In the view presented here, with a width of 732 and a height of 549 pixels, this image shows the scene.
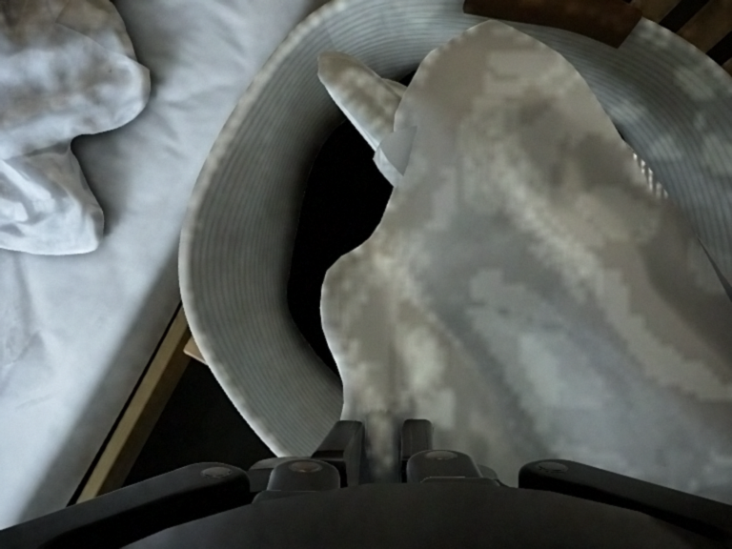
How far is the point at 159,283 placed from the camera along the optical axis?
0.835 m

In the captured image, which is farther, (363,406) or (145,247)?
(145,247)

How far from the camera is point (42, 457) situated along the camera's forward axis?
2.613ft

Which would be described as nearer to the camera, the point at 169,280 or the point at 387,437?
the point at 387,437

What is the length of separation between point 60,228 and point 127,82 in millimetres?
180

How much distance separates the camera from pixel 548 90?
17.5cm

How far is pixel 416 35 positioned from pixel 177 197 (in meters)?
0.388

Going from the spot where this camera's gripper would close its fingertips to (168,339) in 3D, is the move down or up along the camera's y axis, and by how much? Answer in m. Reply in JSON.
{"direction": "down", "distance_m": 0.045}

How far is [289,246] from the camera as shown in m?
0.652

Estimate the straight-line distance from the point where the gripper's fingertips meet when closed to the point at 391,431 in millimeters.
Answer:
16

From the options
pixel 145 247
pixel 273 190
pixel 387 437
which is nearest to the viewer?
pixel 387 437

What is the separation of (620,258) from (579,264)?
10 mm

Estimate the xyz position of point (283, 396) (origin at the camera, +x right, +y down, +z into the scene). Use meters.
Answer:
(-0.063, 0.093, 0.520)

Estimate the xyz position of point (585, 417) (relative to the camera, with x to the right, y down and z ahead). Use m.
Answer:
(0.056, 0.036, 0.171)

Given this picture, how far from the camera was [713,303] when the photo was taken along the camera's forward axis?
0.167 meters

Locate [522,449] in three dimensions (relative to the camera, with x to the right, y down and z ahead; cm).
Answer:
(4.4, 4.9, 18.8)

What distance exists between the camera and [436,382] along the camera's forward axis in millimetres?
172

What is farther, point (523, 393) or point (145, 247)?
point (145, 247)

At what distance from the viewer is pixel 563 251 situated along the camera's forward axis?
0.515 feet

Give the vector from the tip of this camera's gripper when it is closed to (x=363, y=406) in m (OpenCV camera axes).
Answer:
(-0.004, -0.015, -0.004)

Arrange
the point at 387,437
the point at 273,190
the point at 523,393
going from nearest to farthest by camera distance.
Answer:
the point at 387,437, the point at 523,393, the point at 273,190

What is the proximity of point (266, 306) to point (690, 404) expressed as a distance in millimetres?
439

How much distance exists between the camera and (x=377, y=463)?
0.149 metres

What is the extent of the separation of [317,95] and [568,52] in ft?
0.668

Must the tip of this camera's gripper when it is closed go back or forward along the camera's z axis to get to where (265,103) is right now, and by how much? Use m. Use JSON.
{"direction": "forward", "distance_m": 0.302}

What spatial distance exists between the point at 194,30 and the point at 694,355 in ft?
2.486

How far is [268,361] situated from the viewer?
0.531 meters
